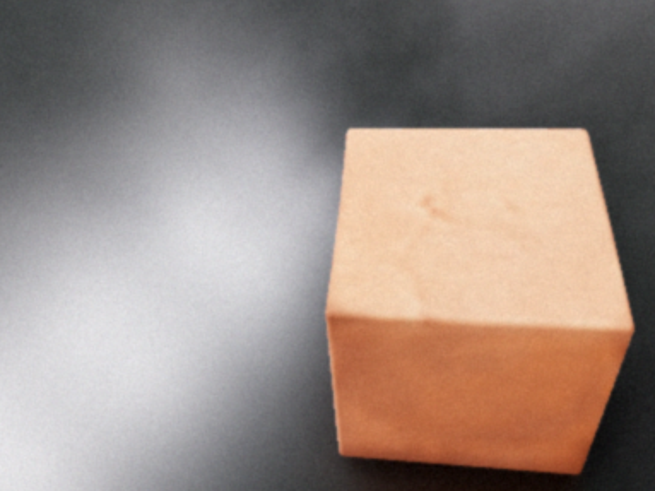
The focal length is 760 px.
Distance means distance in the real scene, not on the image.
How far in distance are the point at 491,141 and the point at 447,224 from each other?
0.059 ft

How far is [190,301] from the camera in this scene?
0.136m

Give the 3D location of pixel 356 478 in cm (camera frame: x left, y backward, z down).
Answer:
(-0.4, -11.2, 3.3)

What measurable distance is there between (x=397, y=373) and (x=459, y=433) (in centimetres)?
1.6

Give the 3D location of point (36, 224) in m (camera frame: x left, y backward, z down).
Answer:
(0.059, -0.151, -0.004)

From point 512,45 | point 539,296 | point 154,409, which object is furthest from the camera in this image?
point 512,45

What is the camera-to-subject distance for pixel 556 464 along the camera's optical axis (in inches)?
4.31

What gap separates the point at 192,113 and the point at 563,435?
108 millimetres

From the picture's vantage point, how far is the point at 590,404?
97 millimetres

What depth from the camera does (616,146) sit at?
157 mm

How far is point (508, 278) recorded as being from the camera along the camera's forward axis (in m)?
0.091

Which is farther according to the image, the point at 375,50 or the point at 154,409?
the point at 375,50

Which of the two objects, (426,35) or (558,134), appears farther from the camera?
(426,35)

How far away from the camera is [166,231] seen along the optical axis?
0.485 feet

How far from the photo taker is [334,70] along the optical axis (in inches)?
7.12

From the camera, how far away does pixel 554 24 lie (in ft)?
0.616

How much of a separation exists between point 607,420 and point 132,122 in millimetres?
116
